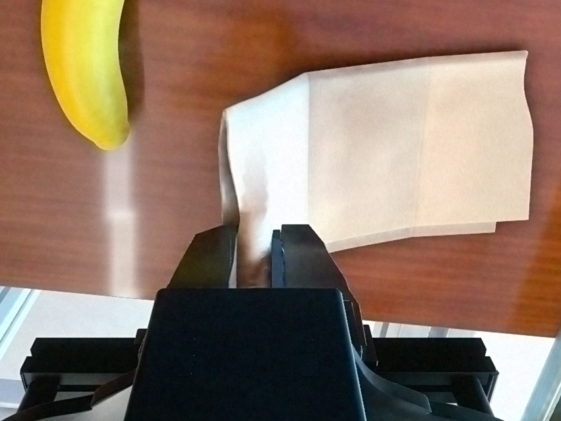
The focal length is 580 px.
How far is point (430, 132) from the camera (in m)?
0.198
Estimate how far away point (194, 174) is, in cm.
21.1
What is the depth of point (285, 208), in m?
0.173
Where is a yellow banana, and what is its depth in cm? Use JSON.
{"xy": [80, 11], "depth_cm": 15.7}
